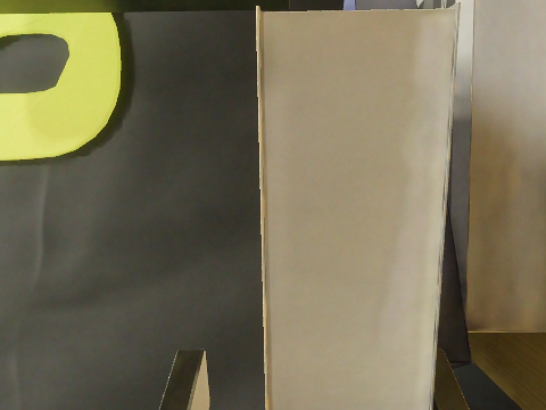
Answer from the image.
From this vantage point, how far off is point (474, 260)? Report lengths in cm. No need to be exact. Spell it out.
Answer: Eighteen centimetres.
ok so point (529, 90) and point (76, 379), which one is further away from the camera in this shot
Answer: Point (76, 379).
Estimate the camera's range to point (258, 372). Report lengths in cm. No need to be exact. Spell it out.
Answer: Sixty-three centimetres.
What's the distance from my viewpoint to point (523, 177)? Report lengths in cm. No need to be exact. Spell it out.
Answer: Eighteen centimetres.
distance camera point (312, 98)
Report lengths in cm. No need to be exact. Spell it out.
Answer: Ten centimetres.
Tell me how far into the scene point (431, 26) sits, measured from the camera. Report lengths in cm. No need to be exact. Spell it out.
Answer: Nine centimetres.
Could you work out the distance between point (258, 372) and point (523, 177)? Report lengths in cm. No need to be exact. Spell it out.
Answer: Fifty-three centimetres.
